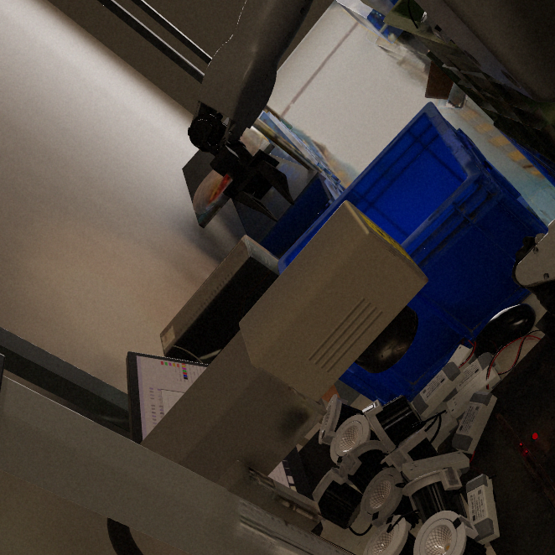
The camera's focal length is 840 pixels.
I want to know how far the white driver box at x=469, y=433 is from the grey column at x=111, y=469. (in cm) Number only.
Answer: 56.8
i need the depth for the white driver box at x=469, y=433
(in cm) Number only.
Answer: 116.0
From the viewpoint of this shot, is pixel x=539, y=106 under 70 centimetres away?
Answer: No
